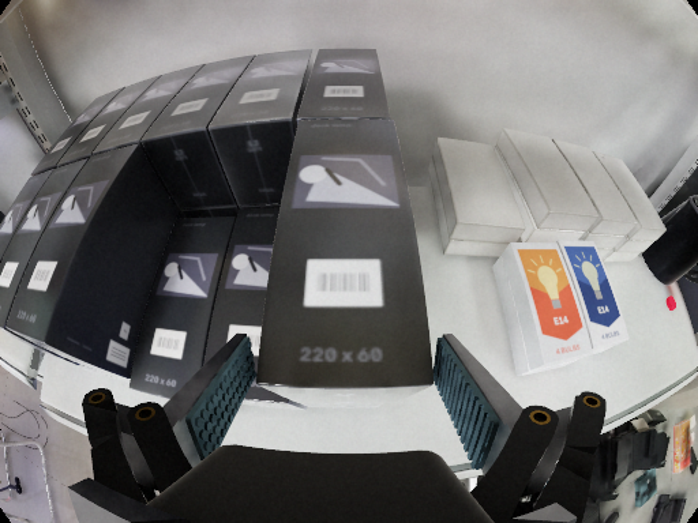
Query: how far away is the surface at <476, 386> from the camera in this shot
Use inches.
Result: I'd say 3.3 in.
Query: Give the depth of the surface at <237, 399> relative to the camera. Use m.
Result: Maybe 0.104 m.
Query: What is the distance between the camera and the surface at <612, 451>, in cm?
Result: 71.2 cm.
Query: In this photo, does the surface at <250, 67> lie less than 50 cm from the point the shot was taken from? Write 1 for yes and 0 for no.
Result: 1
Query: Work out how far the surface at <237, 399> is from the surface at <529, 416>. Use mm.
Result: Estimated: 103 mm.
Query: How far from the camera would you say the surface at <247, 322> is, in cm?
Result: Approximately 22.8 cm.
